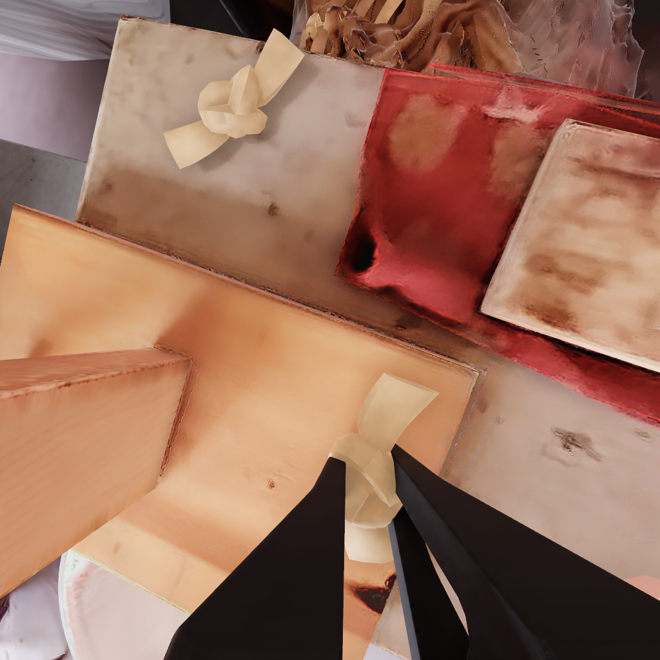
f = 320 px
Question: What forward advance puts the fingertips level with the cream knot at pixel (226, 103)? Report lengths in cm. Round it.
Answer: 6

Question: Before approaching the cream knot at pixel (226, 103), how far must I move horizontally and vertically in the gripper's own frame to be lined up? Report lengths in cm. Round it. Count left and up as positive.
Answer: [5, 13]

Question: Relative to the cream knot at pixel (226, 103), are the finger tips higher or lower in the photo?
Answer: lower

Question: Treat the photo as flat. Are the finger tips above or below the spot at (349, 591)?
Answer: above

